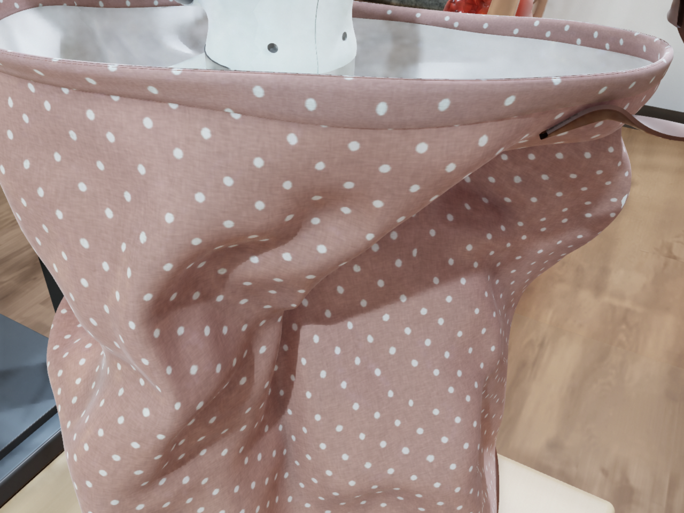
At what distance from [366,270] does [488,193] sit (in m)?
0.100

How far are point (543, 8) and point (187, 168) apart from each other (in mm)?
1679

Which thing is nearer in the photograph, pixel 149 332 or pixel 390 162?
pixel 390 162

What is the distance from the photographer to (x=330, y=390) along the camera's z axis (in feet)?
1.270

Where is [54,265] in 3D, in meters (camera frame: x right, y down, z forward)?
(-0.127, 0.004, 0.283)

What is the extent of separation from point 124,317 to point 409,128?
0.135 metres

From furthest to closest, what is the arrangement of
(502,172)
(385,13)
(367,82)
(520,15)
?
(520,15) → (385,13) → (502,172) → (367,82)

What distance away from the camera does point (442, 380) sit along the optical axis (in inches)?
15.93

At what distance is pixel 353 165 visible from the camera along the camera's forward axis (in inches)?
8.94

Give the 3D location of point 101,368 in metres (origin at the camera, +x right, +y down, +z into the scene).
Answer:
(-0.128, 0.060, 0.340)

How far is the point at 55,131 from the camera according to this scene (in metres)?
0.248

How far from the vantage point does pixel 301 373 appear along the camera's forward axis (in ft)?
1.268

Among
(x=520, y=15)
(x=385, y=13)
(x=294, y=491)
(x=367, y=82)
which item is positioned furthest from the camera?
(x=520, y=15)

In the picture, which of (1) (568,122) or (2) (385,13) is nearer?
(1) (568,122)

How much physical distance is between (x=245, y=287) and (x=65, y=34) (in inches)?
8.69

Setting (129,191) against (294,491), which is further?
(294,491)

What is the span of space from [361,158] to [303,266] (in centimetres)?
6.6

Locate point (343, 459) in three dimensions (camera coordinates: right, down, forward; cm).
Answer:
(0.1, 12.7, 40.0)

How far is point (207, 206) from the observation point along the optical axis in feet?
0.762

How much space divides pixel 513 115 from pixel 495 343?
23.7 centimetres

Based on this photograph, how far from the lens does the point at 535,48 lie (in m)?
0.458

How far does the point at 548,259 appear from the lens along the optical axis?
47.1 cm

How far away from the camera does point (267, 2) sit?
12.48 inches
